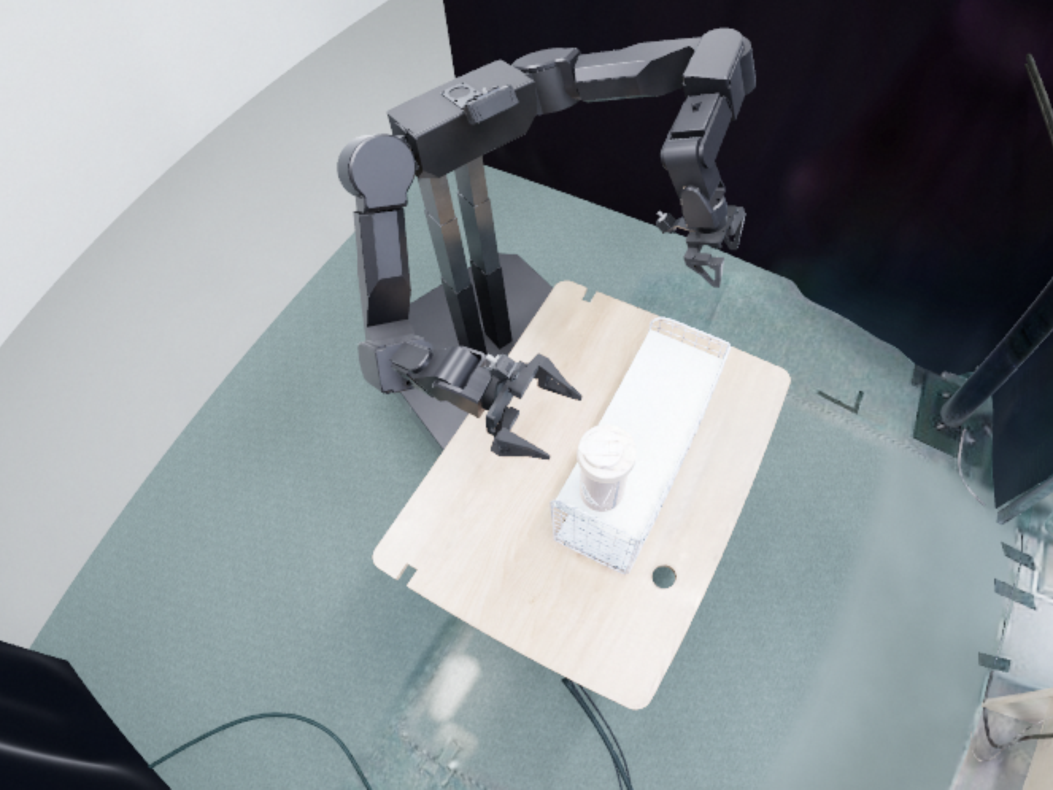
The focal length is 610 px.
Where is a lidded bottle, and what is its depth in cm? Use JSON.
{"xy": [602, 460], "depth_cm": 80.5}
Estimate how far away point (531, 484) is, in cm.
119.5
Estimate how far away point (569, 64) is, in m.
1.085
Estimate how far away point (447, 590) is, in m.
1.080
